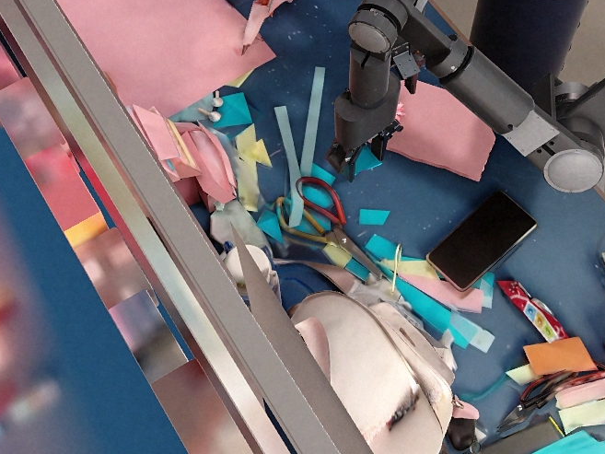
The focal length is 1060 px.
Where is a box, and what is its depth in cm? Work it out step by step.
Pixel: (156, 346)
Endpoints: (129, 348), (167, 326)
Size in pixels = √((167 - 129)² + (348 - 326)²) = 44 px
True size ≈ 6.0 cm
Distance = focal length × true size / size in pixels = 1060 × 6.0 / 44 = 144.5 cm
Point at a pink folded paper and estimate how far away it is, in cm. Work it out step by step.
Pixel: (209, 158)
Endpoints: (198, 130), (223, 204)
Size in pixels = √((223 - 198)² + (204 - 130)²) = 78 px
True size ≈ 12.1 cm
Distance = focal length × true size / size in pixels = 1060 × 12.1 / 78 = 164.4 cm
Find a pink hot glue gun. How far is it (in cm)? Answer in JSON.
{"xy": [266, 4], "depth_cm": 169.5}
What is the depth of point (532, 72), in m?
1.888
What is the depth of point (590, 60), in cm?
253.7
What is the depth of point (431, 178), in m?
1.620
